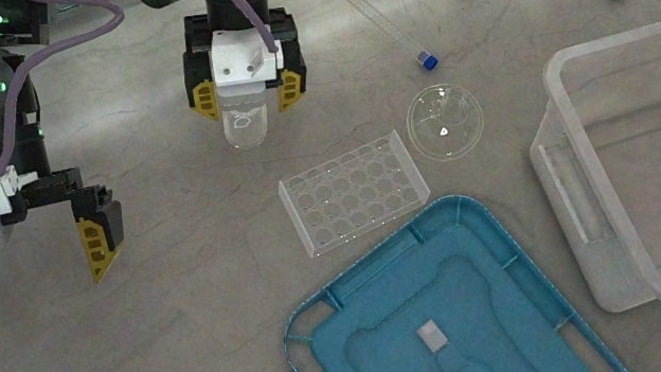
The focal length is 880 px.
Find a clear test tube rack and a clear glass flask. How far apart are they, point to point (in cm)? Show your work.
Clear test tube rack: at (383, 201), depth ≈ 86.0 cm
Clear glass flask: at (449, 120), depth ≈ 86.3 cm
Difference across the image ≈ 10.3 cm
Depth difference = 86.3 − 86.0 = 0.3 cm
Distance = √(difference across the image² + depth difference²) = √(10.3² + 0.3²) = 10.3 cm
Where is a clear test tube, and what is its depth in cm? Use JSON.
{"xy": [380, 23], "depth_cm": 97.2}
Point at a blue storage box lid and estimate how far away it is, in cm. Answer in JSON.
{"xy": [443, 315], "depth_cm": 83.9}
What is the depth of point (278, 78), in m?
0.757
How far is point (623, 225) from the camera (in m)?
0.715
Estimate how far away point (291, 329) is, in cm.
82.5
